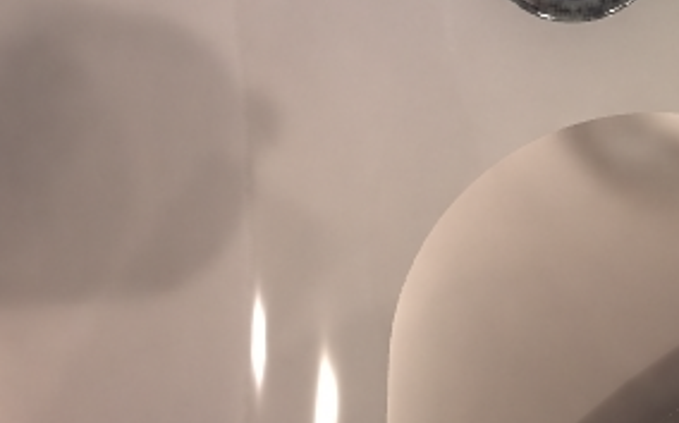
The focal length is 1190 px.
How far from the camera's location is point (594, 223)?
0.336ft

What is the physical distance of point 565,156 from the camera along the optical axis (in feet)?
0.470

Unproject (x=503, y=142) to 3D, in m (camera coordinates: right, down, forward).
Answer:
(0.053, -0.023, 0.384)

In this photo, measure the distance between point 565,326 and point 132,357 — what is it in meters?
0.286

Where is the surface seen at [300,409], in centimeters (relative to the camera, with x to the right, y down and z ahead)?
(-1.2, 6.3, 37.8)

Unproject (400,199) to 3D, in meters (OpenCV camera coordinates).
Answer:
(0.020, -0.004, 0.383)

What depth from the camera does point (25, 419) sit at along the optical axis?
33.5cm

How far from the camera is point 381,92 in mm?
380

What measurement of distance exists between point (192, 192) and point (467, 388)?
10.94 inches

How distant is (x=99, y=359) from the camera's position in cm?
34.9

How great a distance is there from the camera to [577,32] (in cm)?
38.0

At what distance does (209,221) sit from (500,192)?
0.746 feet

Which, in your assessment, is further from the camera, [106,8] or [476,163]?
[476,163]

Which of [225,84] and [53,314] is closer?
[53,314]

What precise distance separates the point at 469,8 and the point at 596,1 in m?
0.040

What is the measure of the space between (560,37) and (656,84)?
3.5 centimetres

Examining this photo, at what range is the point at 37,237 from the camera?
33.7 centimetres

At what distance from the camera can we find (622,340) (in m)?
0.071

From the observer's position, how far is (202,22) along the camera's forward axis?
0.362 m

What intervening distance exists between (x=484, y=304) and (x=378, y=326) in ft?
0.914

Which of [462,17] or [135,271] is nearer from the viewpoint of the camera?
[135,271]
